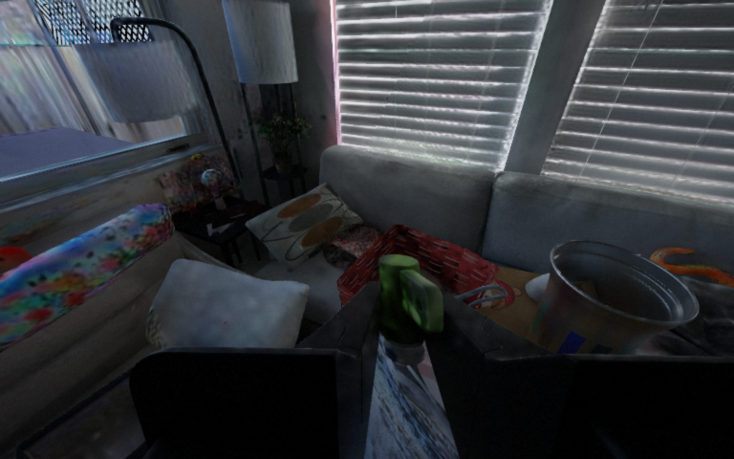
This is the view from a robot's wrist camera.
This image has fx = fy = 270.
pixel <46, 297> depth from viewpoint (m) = 0.66
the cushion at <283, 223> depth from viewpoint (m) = 1.14
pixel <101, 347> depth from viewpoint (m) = 0.95
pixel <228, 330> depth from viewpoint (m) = 0.82
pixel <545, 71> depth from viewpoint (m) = 1.02
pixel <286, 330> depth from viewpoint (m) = 0.83
